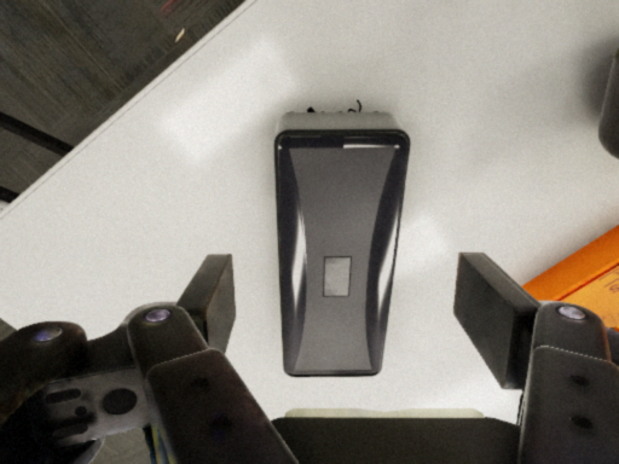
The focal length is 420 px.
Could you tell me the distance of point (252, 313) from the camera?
0.220 m

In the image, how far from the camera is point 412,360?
0.778 feet

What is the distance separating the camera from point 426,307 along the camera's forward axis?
218 millimetres

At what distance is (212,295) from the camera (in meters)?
0.099

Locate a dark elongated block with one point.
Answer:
(339, 322)

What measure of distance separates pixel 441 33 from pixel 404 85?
22mm

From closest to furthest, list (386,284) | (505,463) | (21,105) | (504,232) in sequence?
(505,463), (386,284), (504,232), (21,105)

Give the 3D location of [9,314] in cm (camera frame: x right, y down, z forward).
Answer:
(-15.7, 4.3, 22.0)

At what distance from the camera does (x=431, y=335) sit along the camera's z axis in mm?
228

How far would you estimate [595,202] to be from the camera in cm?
18.8

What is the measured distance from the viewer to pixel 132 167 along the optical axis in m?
0.179

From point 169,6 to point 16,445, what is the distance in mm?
1227

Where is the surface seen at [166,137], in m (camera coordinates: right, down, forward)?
(-0.059, -0.039, 0.172)

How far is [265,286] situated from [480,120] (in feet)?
0.406

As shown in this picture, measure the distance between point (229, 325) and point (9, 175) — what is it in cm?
152.5

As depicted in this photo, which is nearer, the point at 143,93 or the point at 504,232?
the point at 143,93

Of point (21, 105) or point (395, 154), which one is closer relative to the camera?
point (395, 154)

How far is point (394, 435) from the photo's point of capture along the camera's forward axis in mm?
58
